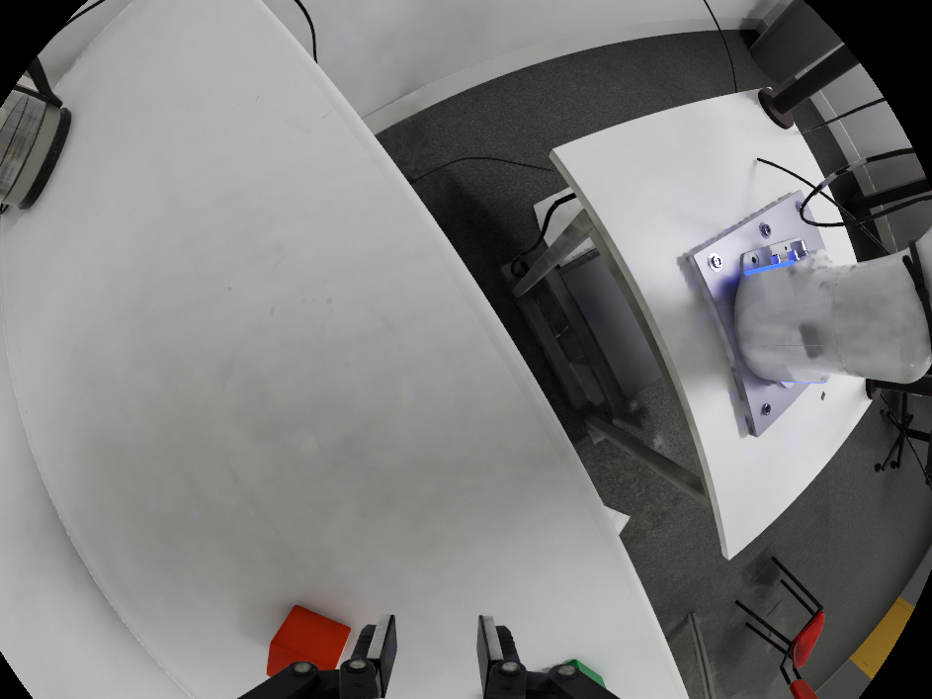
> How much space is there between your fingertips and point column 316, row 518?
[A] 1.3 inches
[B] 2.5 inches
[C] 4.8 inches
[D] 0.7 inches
[C] 4.8 inches
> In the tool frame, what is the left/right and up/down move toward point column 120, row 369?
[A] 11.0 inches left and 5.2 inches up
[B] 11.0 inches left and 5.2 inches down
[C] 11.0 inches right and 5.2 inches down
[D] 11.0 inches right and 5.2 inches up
[A] 11.0 inches left and 5.2 inches up
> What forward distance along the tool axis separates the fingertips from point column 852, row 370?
1.0 inches
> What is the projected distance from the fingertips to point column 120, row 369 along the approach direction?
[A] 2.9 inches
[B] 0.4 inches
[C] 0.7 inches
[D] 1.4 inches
[A] 2.9 inches
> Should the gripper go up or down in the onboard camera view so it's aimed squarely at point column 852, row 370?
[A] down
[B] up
[B] up
